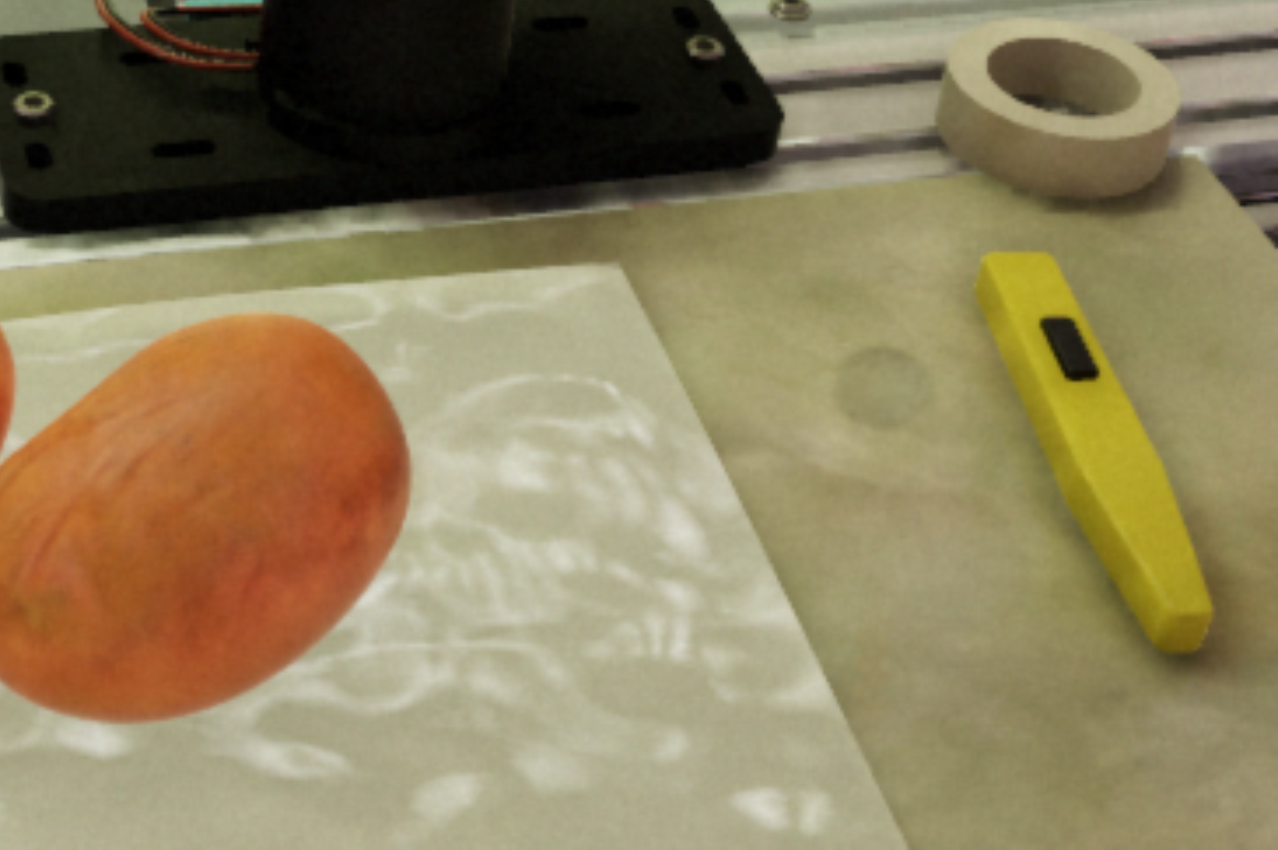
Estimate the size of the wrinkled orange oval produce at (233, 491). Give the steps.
Actual size ≈ 9.0 cm
Opposite edges: (0, 683), (374, 377)
Apparent size = √((374 - 0)² + (683 - 377)²) = 483 px
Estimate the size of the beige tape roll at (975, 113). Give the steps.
Actual size ≈ 5.8 cm
Opposite edges: (942, 79), (1169, 136)
Apparent size = √((1169 - 942)² + (136 - 79)²) = 234 px
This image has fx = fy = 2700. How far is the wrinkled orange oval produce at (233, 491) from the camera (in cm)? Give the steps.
Depth = focal length × actual size / apparent size = 2700 × 9.0 / 483 = 50.3 cm
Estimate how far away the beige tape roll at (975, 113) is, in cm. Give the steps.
Depth = focal length × actual size / apparent size = 2700 × 5.8 / 234 = 66.9 cm
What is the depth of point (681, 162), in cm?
68.2
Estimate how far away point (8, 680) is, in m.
0.494
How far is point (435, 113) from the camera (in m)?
0.657
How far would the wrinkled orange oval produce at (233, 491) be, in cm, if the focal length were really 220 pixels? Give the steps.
Depth = focal length × actual size / apparent size = 220 × 9.0 / 483 = 4.1 cm
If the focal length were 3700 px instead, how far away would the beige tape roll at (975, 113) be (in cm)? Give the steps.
Depth = focal length × actual size / apparent size = 3700 × 5.8 / 234 = 91.7 cm
